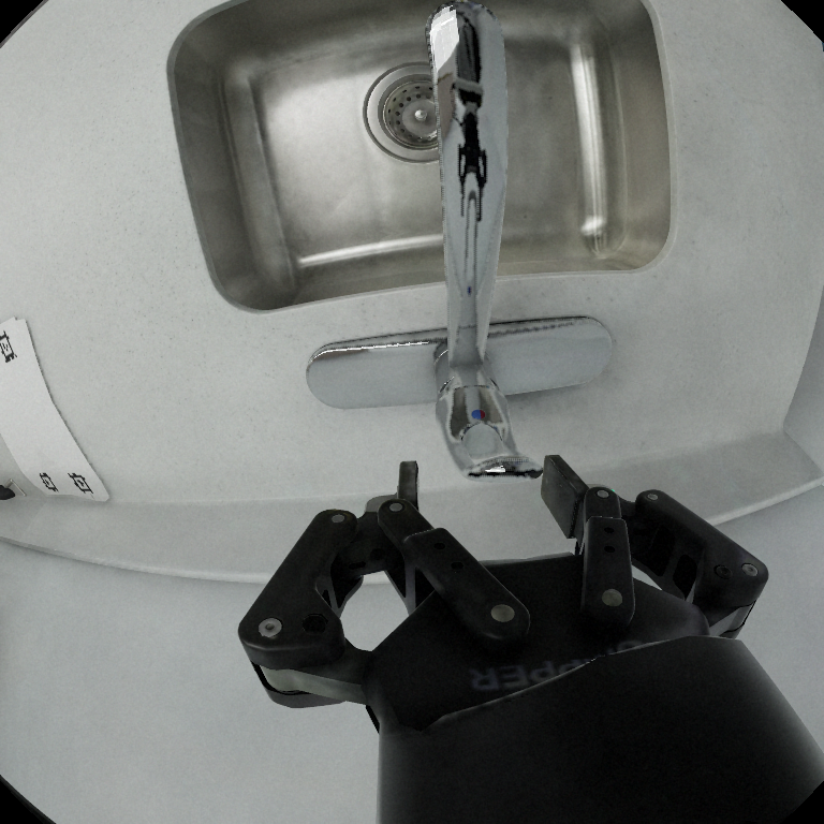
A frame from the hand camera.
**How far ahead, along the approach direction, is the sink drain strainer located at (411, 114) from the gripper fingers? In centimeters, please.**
approximately 26.1 centimeters

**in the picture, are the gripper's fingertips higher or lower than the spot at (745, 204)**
lower

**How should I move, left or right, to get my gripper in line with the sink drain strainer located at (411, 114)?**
left

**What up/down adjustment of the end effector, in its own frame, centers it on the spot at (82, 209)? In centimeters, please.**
18.5 centimeters up

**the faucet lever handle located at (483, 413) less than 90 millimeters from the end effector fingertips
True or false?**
true

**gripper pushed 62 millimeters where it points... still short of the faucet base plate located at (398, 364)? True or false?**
true

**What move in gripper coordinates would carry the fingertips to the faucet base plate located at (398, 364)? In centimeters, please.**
4.0 centimeters left, then 2.6 centimeters up, then 13.0 centimeters forward

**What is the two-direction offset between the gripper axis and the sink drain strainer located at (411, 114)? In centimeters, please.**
3.0 centimeters left, then 29.3 centimeters up

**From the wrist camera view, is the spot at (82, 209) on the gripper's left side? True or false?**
true

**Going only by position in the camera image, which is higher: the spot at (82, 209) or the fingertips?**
the spot at (82, 209)

